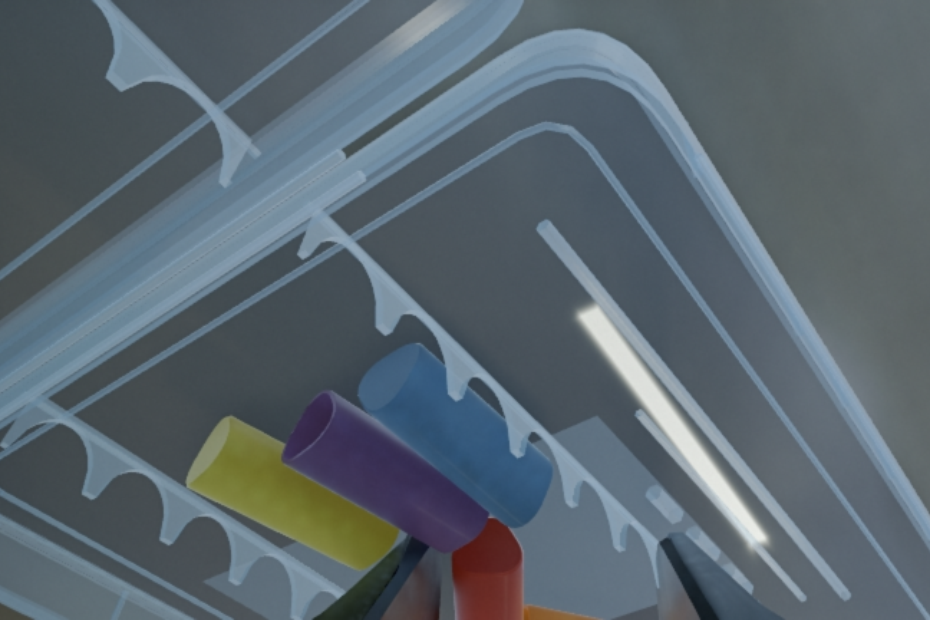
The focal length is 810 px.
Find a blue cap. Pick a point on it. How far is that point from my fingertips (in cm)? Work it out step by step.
Where the fingertips would meet: pixel (543, 528), depth ≈ 14.0 cm
Blue cap: pixel (485, 454), depth ≈ 11.9 cm
Forward = object depth - fingertip depth = 11.9 - 14.0 = -2.1 cm
Right of the fingertips ≈ -0.8 cm
Down from the fingertips ≈ -1.6 cm
Total distance = √(forward² + right² + down²) = √((-2.1)² + (-0.8)² + (-1.6)²) = 2.8 cm
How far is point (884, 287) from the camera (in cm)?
11.5
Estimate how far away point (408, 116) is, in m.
0.097
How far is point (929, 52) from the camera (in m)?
0.093
